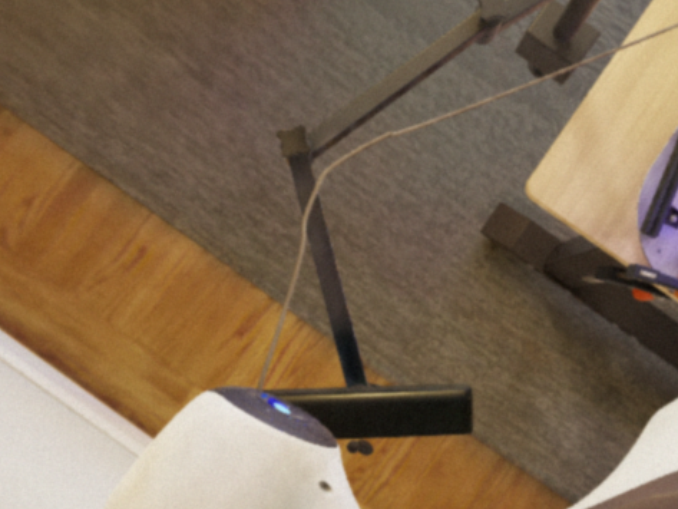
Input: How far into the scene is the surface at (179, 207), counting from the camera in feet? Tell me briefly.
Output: Somewhere near 6.0 ft.
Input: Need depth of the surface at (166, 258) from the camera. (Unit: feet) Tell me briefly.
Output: About 6.0 ft.
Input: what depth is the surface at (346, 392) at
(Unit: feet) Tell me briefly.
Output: Roughly 2.0 ft.
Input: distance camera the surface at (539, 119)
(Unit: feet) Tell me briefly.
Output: That's 6.0 ft.
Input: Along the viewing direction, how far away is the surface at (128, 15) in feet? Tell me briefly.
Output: Somewhere near 6.2 ft.
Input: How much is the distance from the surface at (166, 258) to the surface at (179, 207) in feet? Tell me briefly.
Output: About 0.4 ft.
